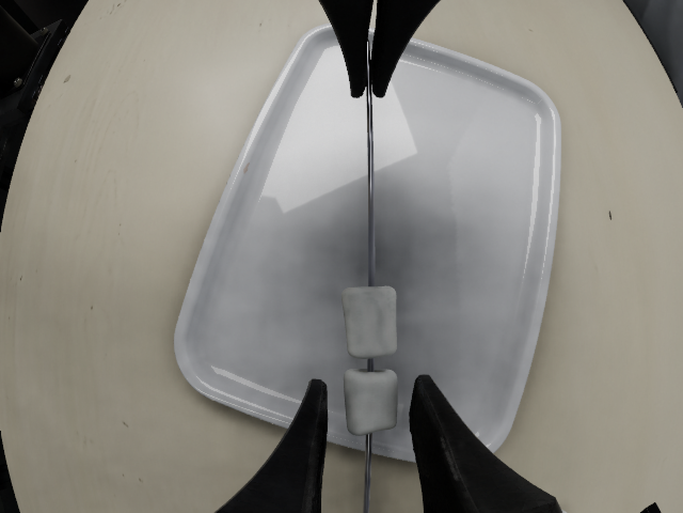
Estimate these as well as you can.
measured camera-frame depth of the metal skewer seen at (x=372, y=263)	12.5 cm
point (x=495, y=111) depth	20.1 cm
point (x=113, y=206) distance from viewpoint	19.2 cm
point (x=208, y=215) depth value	19.1 cm
